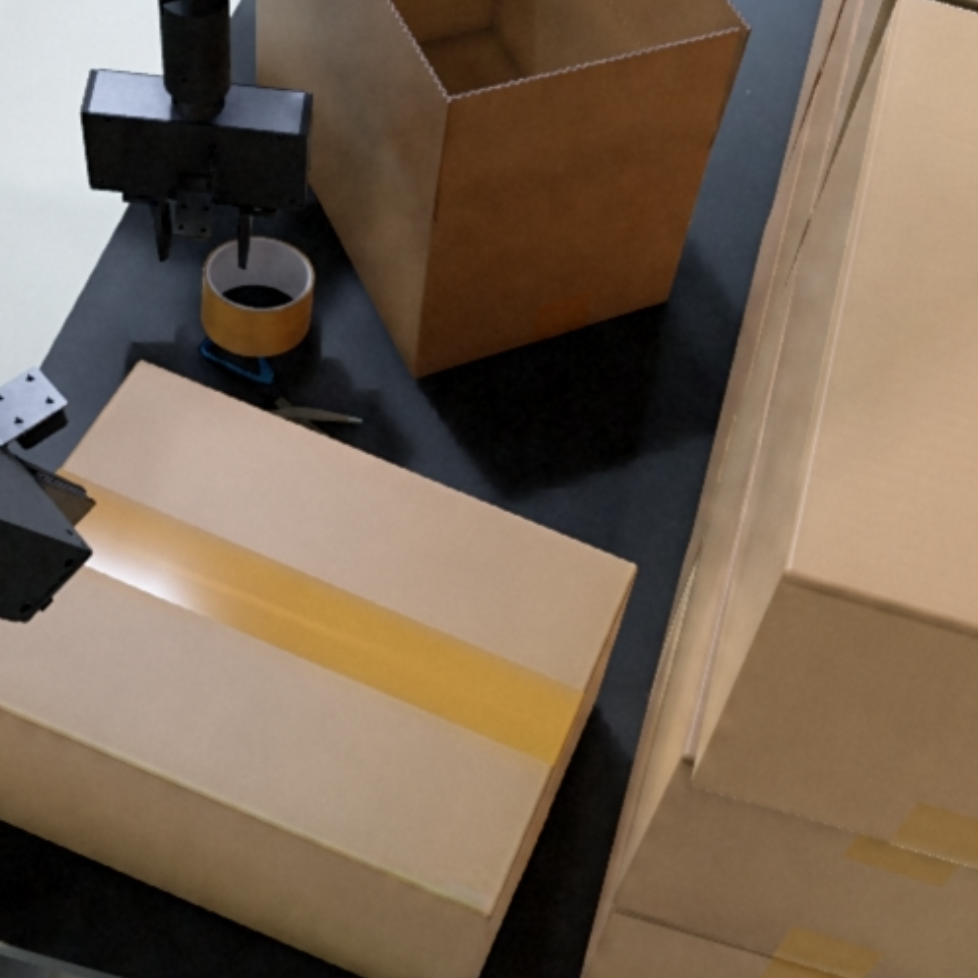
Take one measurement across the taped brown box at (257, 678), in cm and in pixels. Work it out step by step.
Real size: about 30.5 cm
Edges: (167, 891), (356, 448)
Size in pixels = sqrt((356 - 167)^2 + (891 - 448)^2) = 482 px
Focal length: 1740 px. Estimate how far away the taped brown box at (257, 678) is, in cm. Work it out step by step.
Depth = focal length * real size / size in pixels = 1740 * 30.5 / 482 = 110.1 cm
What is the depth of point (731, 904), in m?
0.937
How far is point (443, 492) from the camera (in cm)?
112.8
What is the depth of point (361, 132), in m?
1.356
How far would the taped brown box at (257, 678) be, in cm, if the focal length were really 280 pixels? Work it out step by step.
Depth = focal length * real size / size in pixels = 280 * 30.5 / 482 = 17.7 cm
